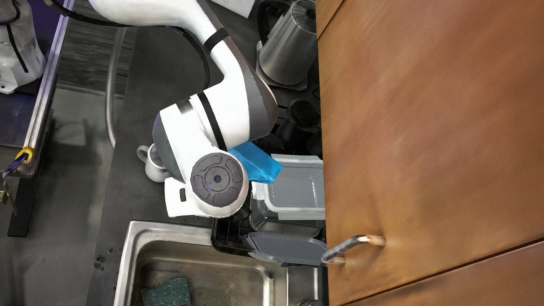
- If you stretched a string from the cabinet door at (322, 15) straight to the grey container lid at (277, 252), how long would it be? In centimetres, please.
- approx. 50.7 cm
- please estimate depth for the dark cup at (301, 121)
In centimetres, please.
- approx. 115.5 cm
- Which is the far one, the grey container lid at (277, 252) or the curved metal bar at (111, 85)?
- the curved metal bar
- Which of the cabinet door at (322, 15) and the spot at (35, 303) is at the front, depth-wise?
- the cabinet door at (322, 15)
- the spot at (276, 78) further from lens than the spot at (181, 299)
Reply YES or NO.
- YES
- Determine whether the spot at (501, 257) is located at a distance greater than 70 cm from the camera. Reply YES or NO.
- NO
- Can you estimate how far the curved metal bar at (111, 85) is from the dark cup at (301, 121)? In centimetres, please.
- approx. 55.2 cm
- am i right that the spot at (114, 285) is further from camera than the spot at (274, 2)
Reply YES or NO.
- NO
